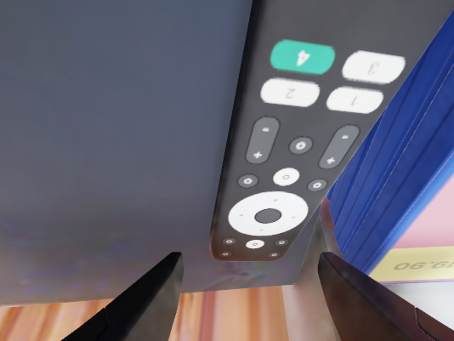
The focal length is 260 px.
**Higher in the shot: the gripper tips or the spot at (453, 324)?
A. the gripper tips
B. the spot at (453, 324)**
A. the gripper tips

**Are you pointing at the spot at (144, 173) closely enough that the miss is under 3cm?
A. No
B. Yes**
A. No

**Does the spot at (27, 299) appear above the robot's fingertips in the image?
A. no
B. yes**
A. no

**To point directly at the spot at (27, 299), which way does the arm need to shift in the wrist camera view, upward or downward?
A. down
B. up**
A. down

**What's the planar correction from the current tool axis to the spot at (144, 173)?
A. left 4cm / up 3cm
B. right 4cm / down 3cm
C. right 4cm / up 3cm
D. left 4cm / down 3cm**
A. left 4cm / up 3cm

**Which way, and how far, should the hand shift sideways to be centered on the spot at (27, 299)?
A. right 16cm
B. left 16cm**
B. left 16cm

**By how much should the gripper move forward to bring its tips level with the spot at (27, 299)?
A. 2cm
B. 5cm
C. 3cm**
B. 5cm

